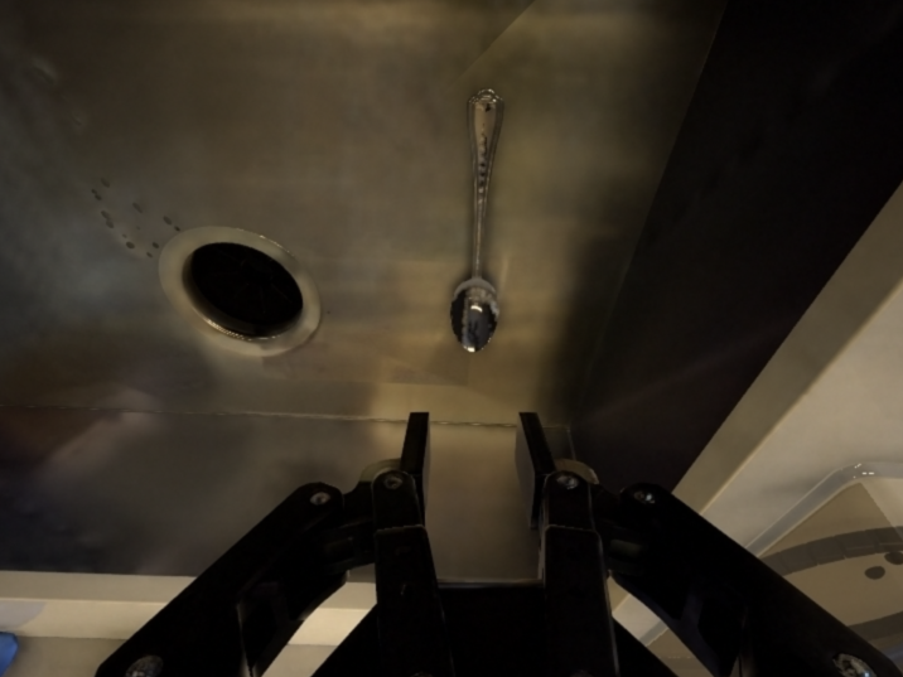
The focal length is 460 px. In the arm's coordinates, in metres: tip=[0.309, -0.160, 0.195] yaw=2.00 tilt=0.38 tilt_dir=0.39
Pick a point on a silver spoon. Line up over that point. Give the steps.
Silver spoon: at (484, 106)
Going straight down, the gripper lands at: (467, 217)
Gap right in the image ≈ 0.008 m
Gap up in the image ≈ 0.065 m
Image right, in the arm's axes = (cos(yaw), sin(yaw)) = (cos(2.00), sin(2.00)) = (-0.416, 0.909)
Image up, in the arm's axes = (-sin(yaw), cos(yaw)) = (-0.909, -0.416)
Move = gap right × image right + gap up × image up = 0.008 × (-0.416, 0.909) + 0.065 × (-0.909, -0.416) = (-0.062, -0.020) m
Target = tip + move = (0.309, -0.160) + (-0.062, -0.020) = (0.247, -0.180) m
Length of the move = √((-0.062)² + (-0.020)²) = 0.065 m
Lined up before moving (within 0.02 m)? 0.065 ≥ 0.02, so no
